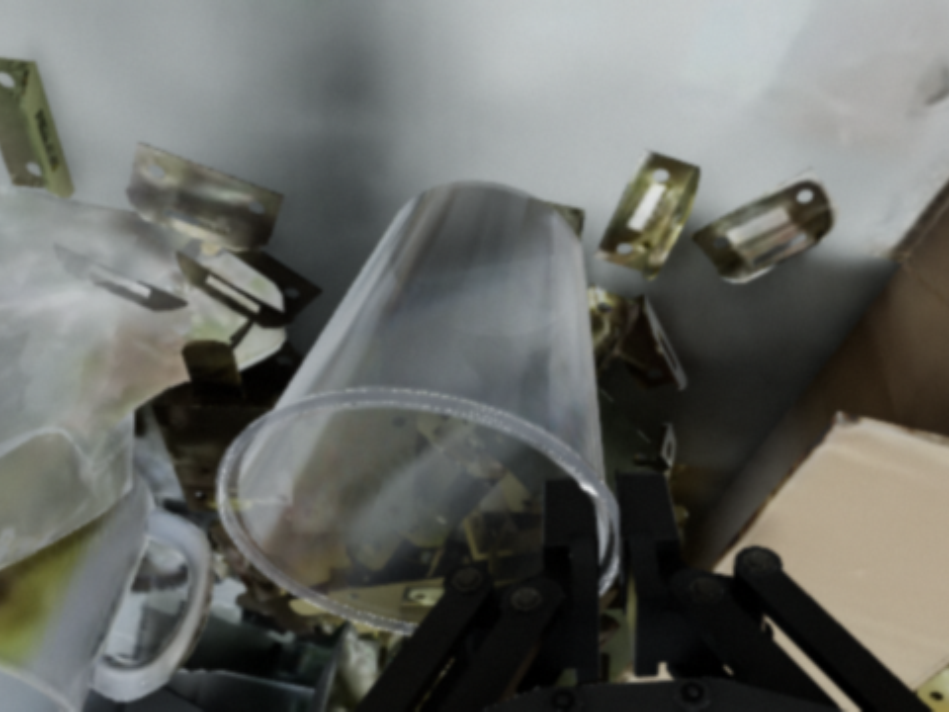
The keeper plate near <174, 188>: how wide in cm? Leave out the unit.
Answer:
2.0
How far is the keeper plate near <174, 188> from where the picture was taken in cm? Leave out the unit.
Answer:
27.5
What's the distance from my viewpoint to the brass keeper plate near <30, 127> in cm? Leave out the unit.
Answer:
24.9
